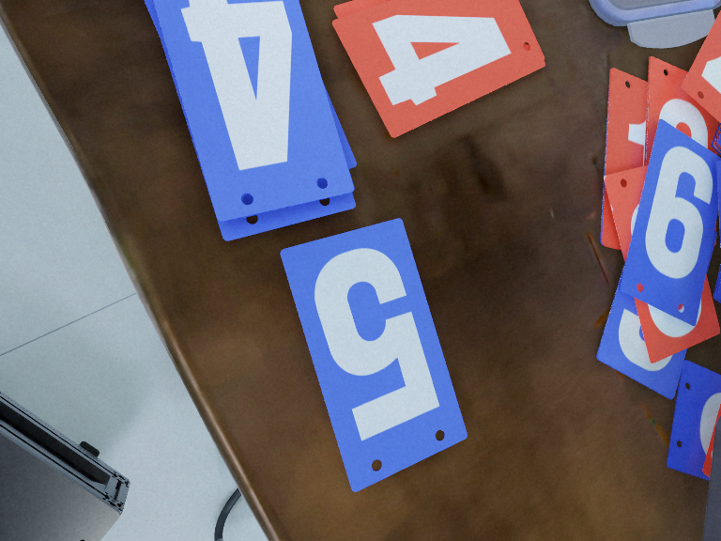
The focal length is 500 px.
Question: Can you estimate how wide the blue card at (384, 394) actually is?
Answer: The blue card at (384, 394): about 3.1 inches.

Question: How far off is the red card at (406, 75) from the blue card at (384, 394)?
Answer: 7.7 inches

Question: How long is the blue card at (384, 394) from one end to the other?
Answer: About 5.5 inches.

